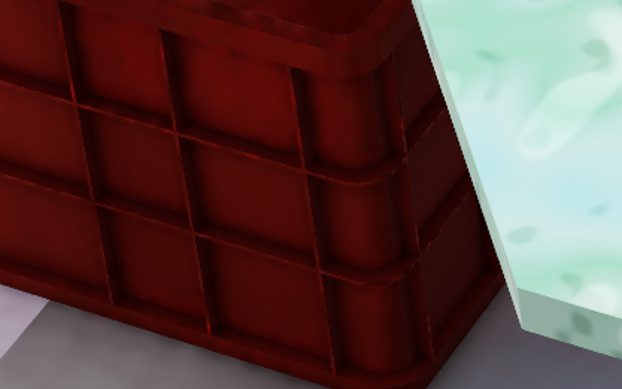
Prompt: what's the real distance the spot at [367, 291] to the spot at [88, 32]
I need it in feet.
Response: 0.9

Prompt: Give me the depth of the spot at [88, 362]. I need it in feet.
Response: 12.5

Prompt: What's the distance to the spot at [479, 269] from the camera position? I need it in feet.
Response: 12.5

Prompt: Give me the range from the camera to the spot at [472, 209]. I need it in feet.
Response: 12.4

